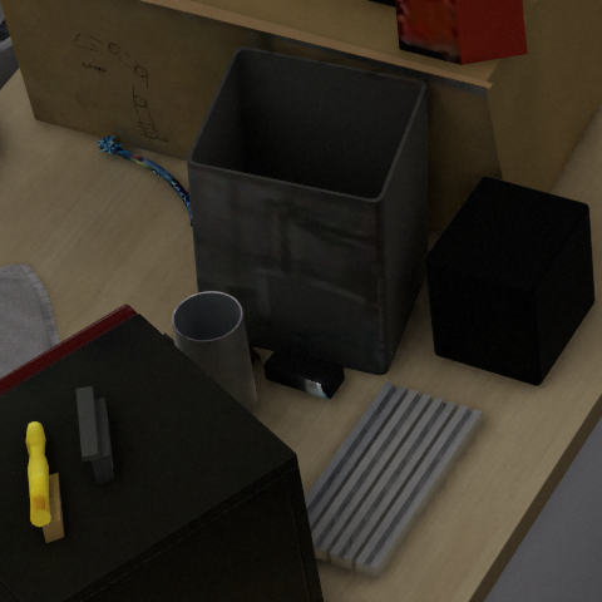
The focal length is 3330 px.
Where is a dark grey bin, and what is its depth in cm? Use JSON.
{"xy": [327, 252], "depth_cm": 423.9}
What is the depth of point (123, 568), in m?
3.799
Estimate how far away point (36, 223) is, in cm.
466.7
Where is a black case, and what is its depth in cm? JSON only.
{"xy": [541, 245], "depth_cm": 422.9}
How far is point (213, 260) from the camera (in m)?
4.346
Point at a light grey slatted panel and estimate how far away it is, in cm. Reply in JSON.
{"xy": [414, 498], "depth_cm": 416.5}
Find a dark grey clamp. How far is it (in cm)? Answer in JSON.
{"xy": [99, 428], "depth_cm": 390.6}
